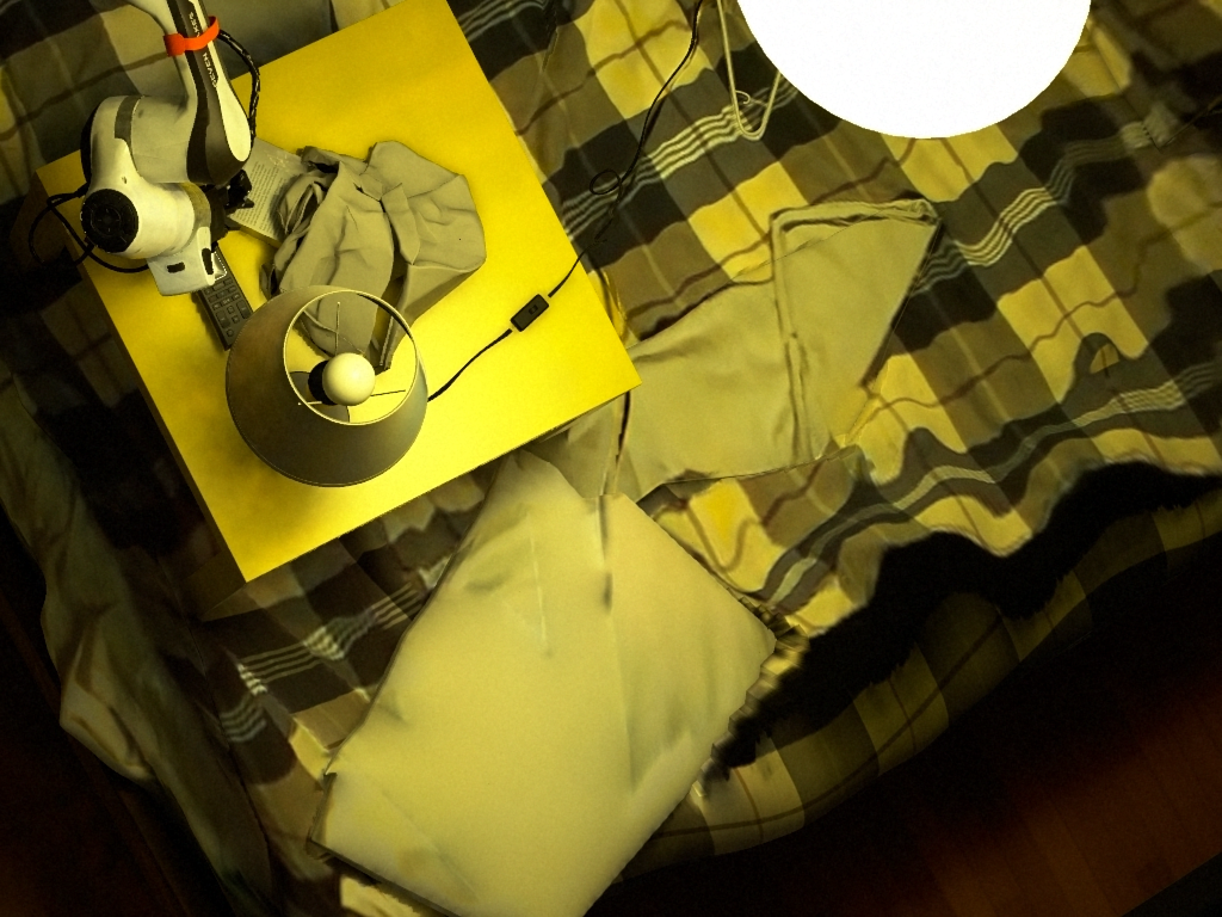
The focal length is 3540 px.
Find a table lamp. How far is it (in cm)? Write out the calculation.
Location: (273, 420)
Endpoints: (225, 386), (428, 386)
Apparent size = 428 − 225 = 203 px
Actual size ≈ 22.9 cm
Distance from the camera = focal length × actual size / apparent size = 3540 × 22.9 / 203 = 399.3 cm
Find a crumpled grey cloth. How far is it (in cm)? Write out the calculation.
Location: (439, 246)
Endpoints: (274, 209), (485, 250)
Apparent size = √((485 − 274)² + (250 − 209)²) = 215 px
Actual size ≈ 25.8 cm
Distance from the camera = focal length × actual size / apparent size = 3540 × 25.8 / 215 = 424.8 cm
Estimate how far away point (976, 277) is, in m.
4.922
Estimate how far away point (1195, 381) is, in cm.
493.2
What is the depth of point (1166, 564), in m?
4.930
